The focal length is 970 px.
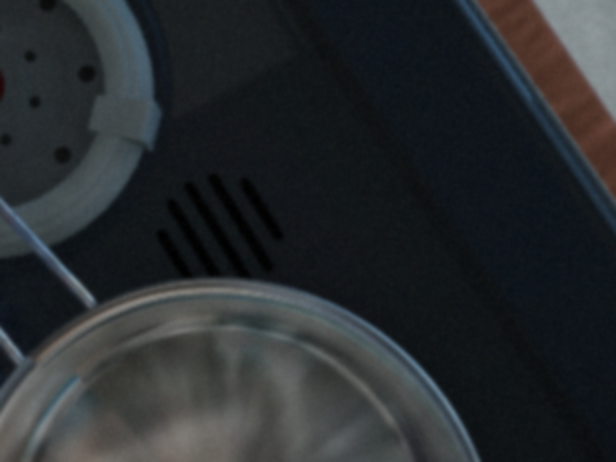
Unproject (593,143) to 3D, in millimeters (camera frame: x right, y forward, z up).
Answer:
(71, 266, 22)

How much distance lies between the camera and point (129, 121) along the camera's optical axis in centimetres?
21.2

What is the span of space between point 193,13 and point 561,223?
93mm

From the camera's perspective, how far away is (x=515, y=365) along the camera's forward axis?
0.217 m

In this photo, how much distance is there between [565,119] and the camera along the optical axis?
26.7cm

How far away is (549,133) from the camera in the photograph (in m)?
0.223

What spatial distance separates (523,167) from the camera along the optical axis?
0.221 metres

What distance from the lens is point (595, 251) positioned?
0.219 metres

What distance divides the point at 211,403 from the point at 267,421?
12 millimetres

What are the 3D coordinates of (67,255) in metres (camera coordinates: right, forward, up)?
(-0.055, 0.216, -0.005)

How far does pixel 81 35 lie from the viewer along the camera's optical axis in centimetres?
22.2

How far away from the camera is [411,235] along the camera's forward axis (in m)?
0.221

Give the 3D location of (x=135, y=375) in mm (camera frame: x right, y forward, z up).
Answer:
(-36, 201, -30)

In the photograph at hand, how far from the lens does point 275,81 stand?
224 millimetres
